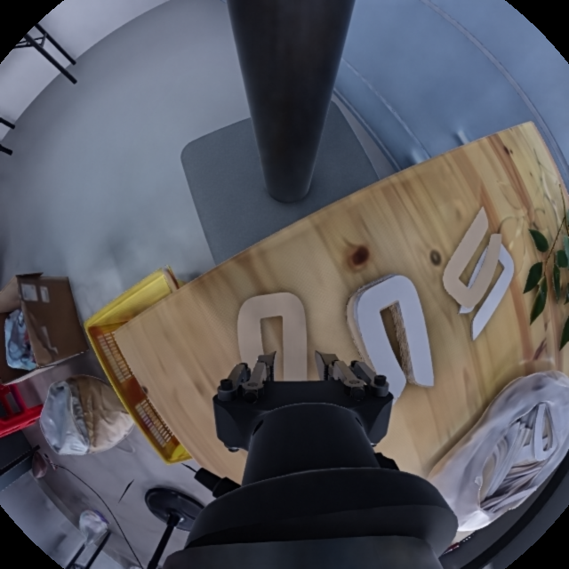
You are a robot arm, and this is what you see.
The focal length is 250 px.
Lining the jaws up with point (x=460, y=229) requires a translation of 19.3 centimetres right and 12.9 centimetres up.
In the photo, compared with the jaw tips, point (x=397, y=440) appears lower.
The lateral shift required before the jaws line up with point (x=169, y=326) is 13.0 centimetres left.
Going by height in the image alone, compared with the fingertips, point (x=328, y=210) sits higher.
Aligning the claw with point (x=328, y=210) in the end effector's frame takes 3.2 centimetres right and 13.9 centimetres up.
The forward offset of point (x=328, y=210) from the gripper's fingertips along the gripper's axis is 0.8 centimetres.
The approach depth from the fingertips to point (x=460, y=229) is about 0.8 centimetres.
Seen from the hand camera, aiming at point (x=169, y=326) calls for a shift up.
